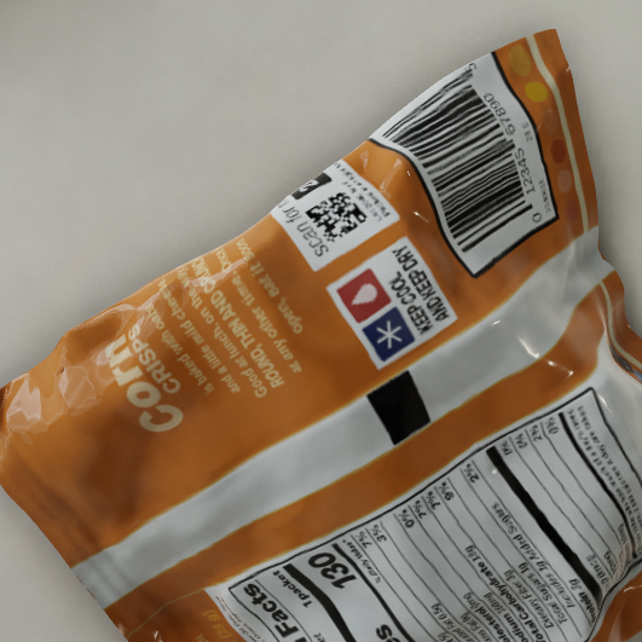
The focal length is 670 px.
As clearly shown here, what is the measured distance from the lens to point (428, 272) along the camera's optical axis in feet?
0.42

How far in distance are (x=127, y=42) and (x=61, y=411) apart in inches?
3.54

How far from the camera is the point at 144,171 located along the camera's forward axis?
0.17 m

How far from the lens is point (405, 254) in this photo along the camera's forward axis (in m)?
0.13

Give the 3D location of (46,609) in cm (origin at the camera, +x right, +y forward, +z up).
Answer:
(-7.1, 17.1, -7.5)

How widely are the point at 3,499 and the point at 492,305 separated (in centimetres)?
13.1

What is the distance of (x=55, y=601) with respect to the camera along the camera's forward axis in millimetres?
171

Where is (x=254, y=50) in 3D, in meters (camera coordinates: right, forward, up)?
(-0.016, 0.164, 0.066)

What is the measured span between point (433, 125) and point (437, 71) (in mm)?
38

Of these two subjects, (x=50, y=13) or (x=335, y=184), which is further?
(x=50, y=13)

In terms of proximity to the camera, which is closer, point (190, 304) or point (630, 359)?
point (190, 304)

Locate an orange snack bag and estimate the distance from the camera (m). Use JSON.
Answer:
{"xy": [324, 600], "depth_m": 0.150}

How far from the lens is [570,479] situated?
138mm

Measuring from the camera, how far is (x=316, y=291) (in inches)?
5.06

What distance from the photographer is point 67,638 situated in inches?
6.78

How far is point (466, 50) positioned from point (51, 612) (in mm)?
177

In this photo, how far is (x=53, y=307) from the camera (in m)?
0.17
